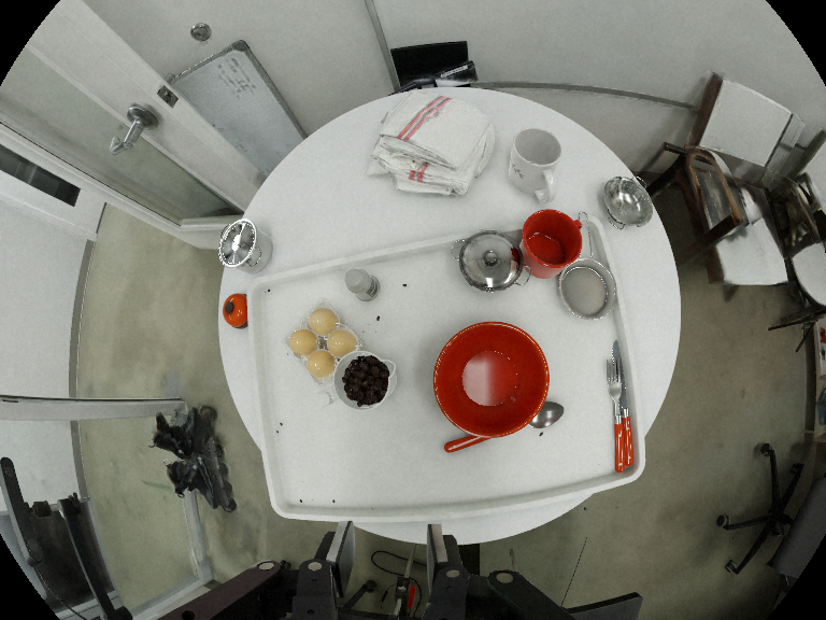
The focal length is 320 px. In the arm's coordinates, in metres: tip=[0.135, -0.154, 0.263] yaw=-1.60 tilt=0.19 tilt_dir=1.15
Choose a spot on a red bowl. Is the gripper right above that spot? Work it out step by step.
Red bowl: pixel (468, 388)
Spot straight below the gripper: (445, 422)
Error right in the picture ≈ 0.035 m
Error up in the picture ≈ 0.055 m
Picture right, in the arm's axes = (cos(yaw), sin(yaw)) = (cos(-1.60), sin(-1.60)) = (-0.029, -1.000)
Picture up, in the arm's axes = (-sin(yaw), cos(yaw)) = (1.000, -0.029)
Move = error right × picture right + error up × picture up = 0.035 × (-0.029, -1.000) + 0.055 × (1.000, -0.029) = (0.054, -0.037) m
Goal = tip + move = (0.135, -0.154) + (0.054, -0.037) = (0.189, -0.191) m
Distance to move = √(0.054² + (-0.037)²) = 0.065 m
Lined up (within 0.02 m)? 0.065 ≥ 0.02, so no
